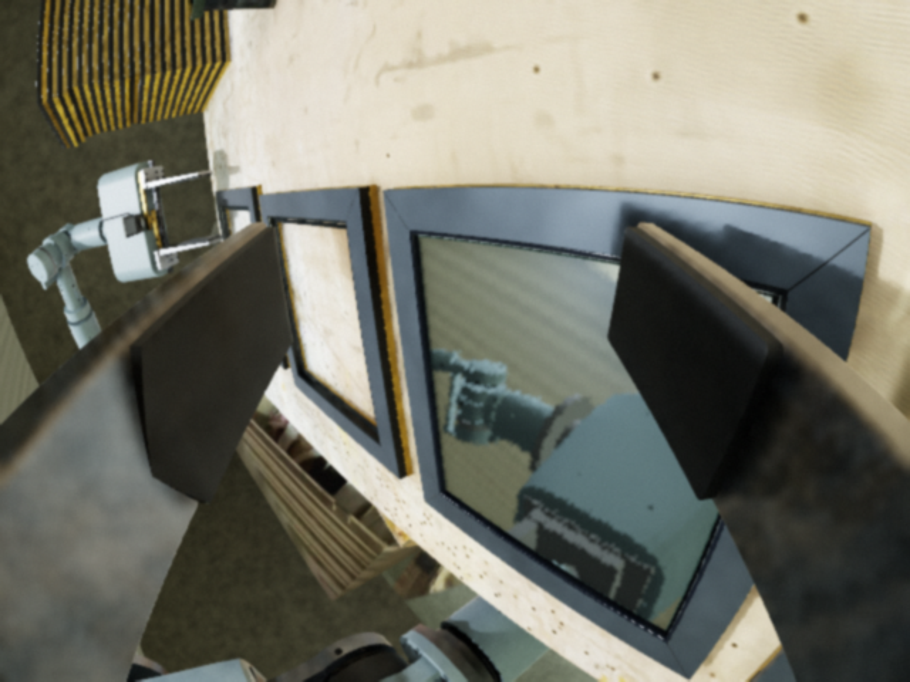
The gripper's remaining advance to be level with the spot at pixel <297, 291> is 28.9 cm.
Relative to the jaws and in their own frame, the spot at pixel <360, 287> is 5.5 cm left, 7.0 cm down and 16.3 cm forward.
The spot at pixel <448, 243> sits 10.7 cm from the gripper's fingertips.
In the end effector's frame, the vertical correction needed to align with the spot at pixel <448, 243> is 2.4 cm down.
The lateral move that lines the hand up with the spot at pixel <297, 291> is 14.4 cm left.
